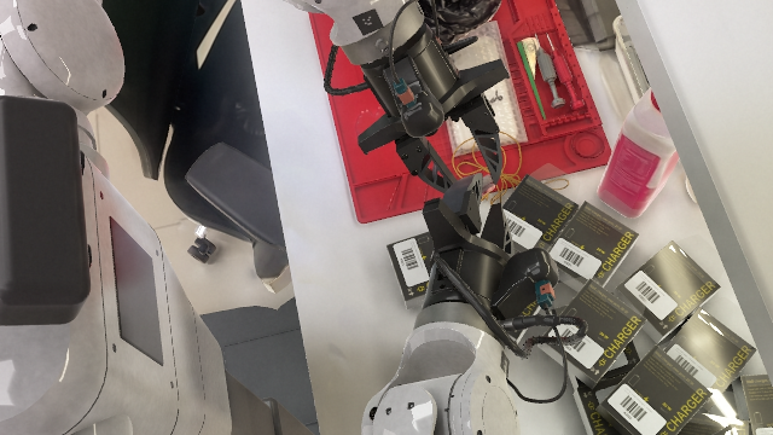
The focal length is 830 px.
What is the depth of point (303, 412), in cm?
173.6
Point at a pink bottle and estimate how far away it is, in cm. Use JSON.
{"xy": [634, 177], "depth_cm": 91.3}
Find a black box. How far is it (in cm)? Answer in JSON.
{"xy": [667, 401], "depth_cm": 85.1}
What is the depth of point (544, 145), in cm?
104.8
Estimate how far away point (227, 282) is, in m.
1.927
